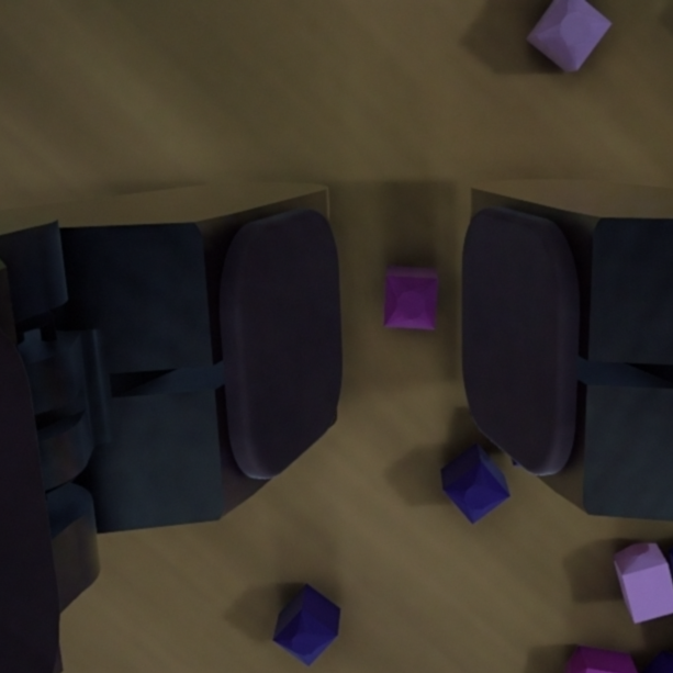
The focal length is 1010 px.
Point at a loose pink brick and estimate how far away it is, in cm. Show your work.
Location: (645, 597)
Opposite edges: (635, 543), (655, 616)
Apparent span = sqrt((655 - 635)^2 + (616 - 543)^2) = 76 px
Actual span ≈ 1.3 cm
Depth = focal length * actual span / apparent span = 1010 * 1.3 / 76 = 17.3 cm
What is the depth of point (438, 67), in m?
0.155
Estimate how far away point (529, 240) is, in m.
0.112
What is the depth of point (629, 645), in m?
0.187
